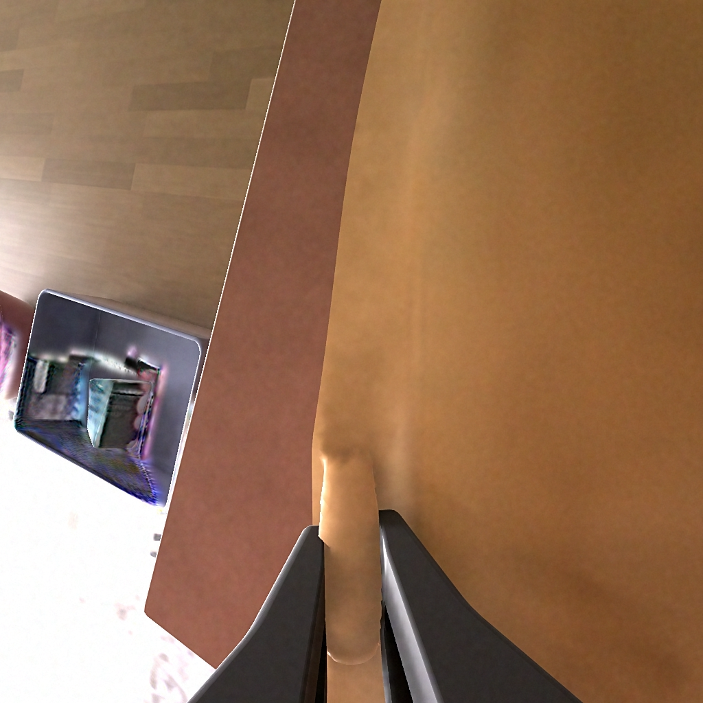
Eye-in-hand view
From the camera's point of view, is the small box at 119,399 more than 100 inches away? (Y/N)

N

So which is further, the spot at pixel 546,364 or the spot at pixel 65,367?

spot at pixel 65,367

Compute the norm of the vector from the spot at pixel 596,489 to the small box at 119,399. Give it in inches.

61.9

